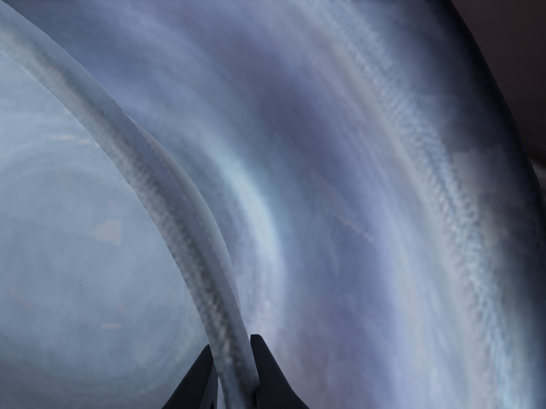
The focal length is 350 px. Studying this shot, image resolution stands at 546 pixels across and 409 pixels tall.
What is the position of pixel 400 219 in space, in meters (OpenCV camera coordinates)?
(0.030, 0.004, 0.083)

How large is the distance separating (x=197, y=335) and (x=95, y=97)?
5.55 inches

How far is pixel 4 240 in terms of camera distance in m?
0.186

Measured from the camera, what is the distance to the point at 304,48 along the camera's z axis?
7.4 centimetres

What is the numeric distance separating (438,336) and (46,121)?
0.182 m

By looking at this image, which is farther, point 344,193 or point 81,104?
point 344,193

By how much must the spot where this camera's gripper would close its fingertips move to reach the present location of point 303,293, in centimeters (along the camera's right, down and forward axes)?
(2.7, -0.4, 6.0)

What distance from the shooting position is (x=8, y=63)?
122 mm

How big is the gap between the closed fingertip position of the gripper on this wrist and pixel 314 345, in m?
0.067

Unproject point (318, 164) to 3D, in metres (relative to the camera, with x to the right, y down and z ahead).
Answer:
(0.015, -0.013, 0.119)

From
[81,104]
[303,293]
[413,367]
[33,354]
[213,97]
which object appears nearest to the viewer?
[81,104]

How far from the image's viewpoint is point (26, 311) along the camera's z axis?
19.2 cm

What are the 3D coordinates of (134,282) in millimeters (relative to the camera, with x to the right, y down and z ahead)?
(-73, 41, 179)

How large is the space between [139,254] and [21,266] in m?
0.073

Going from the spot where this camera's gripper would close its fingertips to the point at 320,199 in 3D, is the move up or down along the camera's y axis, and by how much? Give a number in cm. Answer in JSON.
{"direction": "up", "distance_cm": 4.9}

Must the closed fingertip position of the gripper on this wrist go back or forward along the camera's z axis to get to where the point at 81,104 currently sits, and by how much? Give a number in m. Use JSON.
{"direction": "back", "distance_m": 0.042}

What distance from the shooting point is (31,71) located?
0.217 feet

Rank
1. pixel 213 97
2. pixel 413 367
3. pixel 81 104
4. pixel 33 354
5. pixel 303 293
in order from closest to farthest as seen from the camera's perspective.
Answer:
1. pixel 81 104
2. pixel 413 367
3. pixel 213 97
4. pixel 303 293
5. pixel 33 354

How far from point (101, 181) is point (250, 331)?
0.116m

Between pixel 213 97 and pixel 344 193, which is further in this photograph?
pixel 213 97

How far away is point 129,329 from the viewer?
185mm

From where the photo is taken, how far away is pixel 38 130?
166mm

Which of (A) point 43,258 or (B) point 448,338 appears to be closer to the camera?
(B) point 448,338

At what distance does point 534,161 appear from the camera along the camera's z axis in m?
0.171

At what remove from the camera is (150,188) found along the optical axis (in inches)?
2.63

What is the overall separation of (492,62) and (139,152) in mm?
104

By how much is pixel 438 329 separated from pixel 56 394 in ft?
0.713
